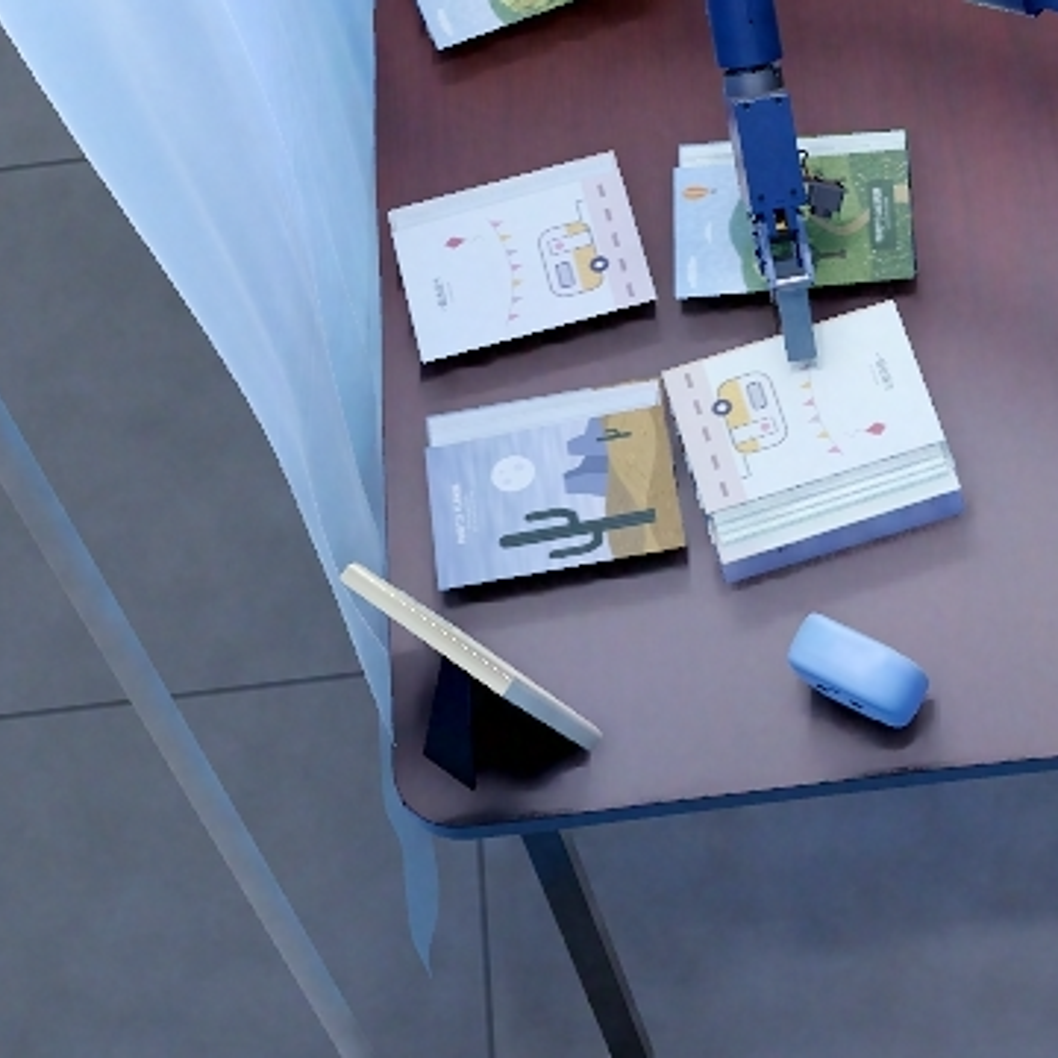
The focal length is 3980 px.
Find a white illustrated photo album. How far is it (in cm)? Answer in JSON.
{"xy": [465, 301], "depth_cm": 294.8}
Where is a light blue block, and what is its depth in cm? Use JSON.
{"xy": [865, 668], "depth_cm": 272.6}
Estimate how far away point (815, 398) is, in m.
2.859
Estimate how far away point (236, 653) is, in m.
3.697
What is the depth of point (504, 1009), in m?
3.520
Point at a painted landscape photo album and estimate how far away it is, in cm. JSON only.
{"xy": [504, 492], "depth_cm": 288.1}
